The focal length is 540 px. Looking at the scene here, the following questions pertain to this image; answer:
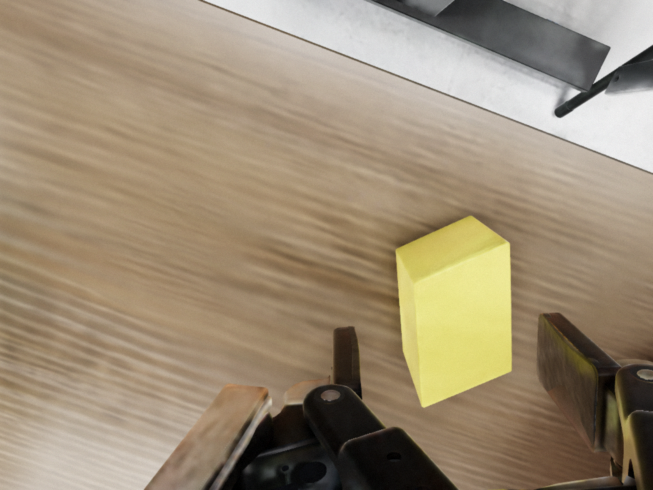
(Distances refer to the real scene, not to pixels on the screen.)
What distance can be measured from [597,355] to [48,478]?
0.202 meters

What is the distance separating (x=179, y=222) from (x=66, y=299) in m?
0.051

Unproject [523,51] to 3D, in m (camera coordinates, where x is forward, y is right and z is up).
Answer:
(0.726, 0.266, 0.262)

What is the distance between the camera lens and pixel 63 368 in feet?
0.648

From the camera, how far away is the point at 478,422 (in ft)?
0.664

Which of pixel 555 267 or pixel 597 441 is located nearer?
pixel 597 441

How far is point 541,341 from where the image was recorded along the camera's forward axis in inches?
6.15

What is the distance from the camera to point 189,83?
0.172m

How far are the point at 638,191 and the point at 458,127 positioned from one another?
0.065m

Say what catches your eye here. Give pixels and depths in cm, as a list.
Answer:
- yellow block [440,354]: 15.3 cm

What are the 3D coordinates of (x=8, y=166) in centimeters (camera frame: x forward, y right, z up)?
(17.9, -10.6, 2.6)

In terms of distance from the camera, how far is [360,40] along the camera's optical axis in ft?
2.609

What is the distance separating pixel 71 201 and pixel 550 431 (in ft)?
0.631

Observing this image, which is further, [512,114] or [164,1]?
[512,114]

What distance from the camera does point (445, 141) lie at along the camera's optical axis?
0.176m

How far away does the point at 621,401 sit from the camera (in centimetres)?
10.7

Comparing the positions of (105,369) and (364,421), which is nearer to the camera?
(364,421)

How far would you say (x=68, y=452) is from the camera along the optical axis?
20.6 centimetres
